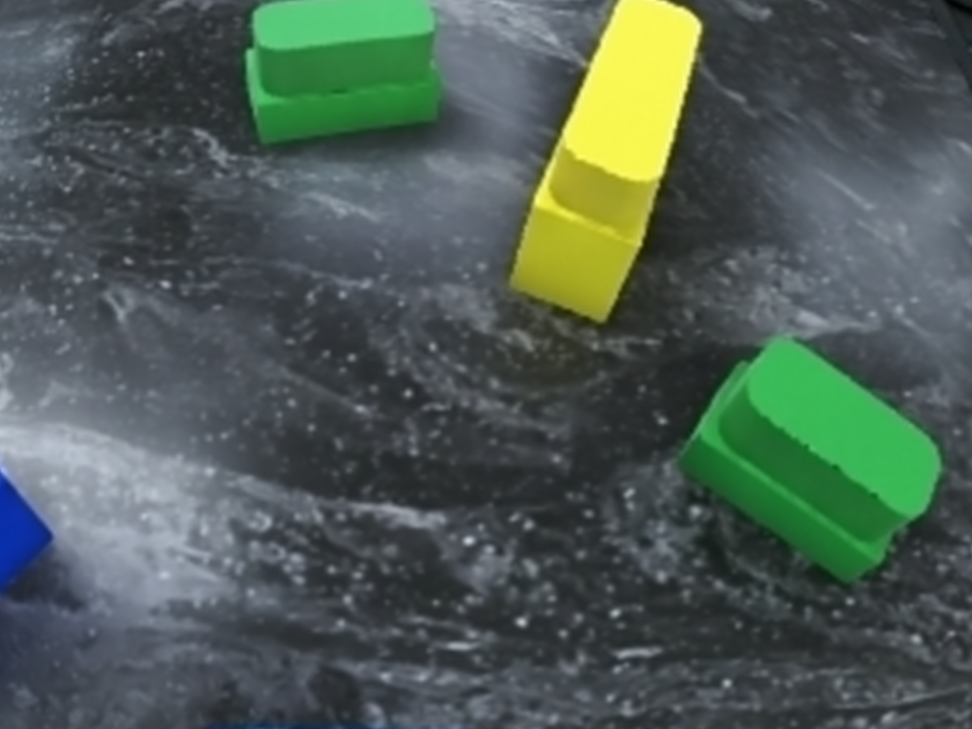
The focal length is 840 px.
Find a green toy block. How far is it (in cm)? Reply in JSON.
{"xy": [803, 473], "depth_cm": 20.0}
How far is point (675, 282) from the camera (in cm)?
26.3
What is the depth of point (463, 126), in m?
0.290
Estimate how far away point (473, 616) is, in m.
0.205
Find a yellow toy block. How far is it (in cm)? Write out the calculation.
Pixel: (574, 234)
Edge pixels: (563, 134), (662, 173)
Apparent size = √((662 − 563)² + (173 − 134)²) = 106 px
True size ≈ 2.8 cm
Depth = focal length × true size ÷ apparent size = 840 × 2.8 ÷ 106 = 22.2 cm
